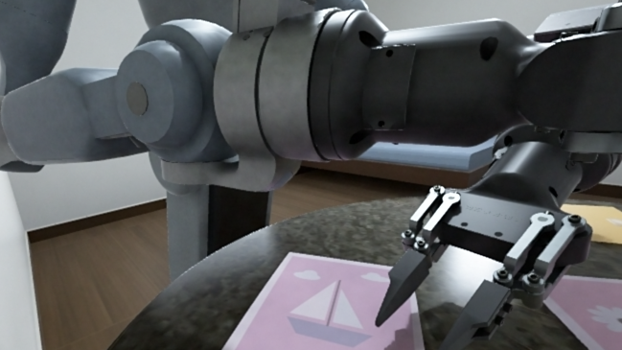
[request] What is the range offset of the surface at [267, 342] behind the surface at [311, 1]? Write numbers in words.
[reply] Three centimetres.
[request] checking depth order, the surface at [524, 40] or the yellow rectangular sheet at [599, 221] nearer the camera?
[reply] The surface at [524, 40].
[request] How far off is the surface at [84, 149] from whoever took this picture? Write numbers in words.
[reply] Twenty centimetres.
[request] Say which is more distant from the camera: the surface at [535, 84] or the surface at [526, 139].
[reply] The surface at [526, 139].
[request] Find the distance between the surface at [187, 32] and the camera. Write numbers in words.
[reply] Seventeen centimetres.
